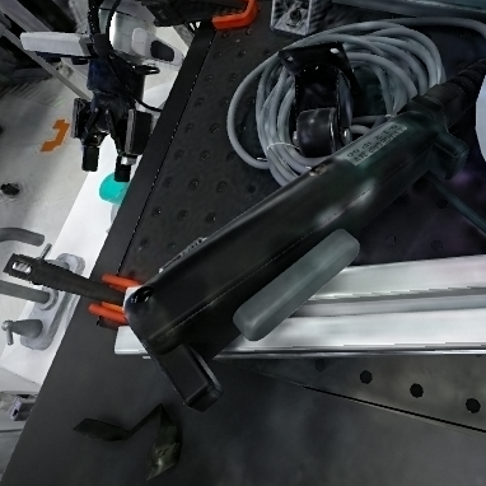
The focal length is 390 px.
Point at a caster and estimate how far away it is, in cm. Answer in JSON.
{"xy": [325, 66], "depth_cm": 23.6}
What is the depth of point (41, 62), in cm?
134.4
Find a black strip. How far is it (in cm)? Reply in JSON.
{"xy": [93, 426], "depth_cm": 24.3}
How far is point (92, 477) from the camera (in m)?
0.246
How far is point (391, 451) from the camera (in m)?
0.198
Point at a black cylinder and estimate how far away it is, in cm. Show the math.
Position in the image: (255, 260)
Edges: (153, 363), (455, 137)
Apparent span = √((455 - 153)² + (363 - 137)²) = 377 px
Physical span ≈ 16.9 cm
Distance = focal length × physical span / apparent span = 390 × 16.9 / 377 = 17.5 cm
